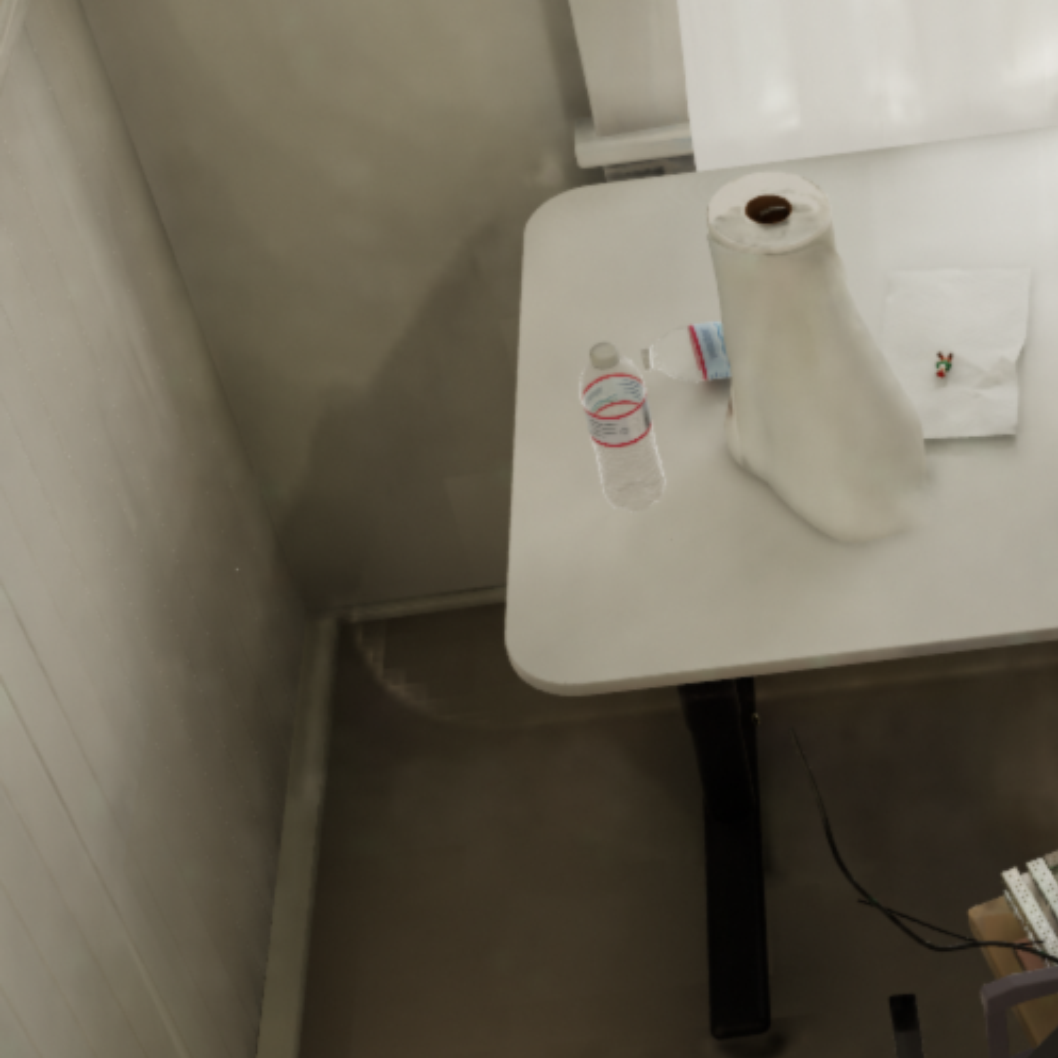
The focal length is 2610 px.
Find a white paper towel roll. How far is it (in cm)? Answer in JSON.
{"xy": [871, 471], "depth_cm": 256.2}
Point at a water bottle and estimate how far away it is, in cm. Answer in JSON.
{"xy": [620, 411], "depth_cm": 253.3}
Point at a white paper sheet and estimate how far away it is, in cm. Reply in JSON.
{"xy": [971, 326], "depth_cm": 277.1}
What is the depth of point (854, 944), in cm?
314.0
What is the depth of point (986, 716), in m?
3.371
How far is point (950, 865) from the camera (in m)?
3.207
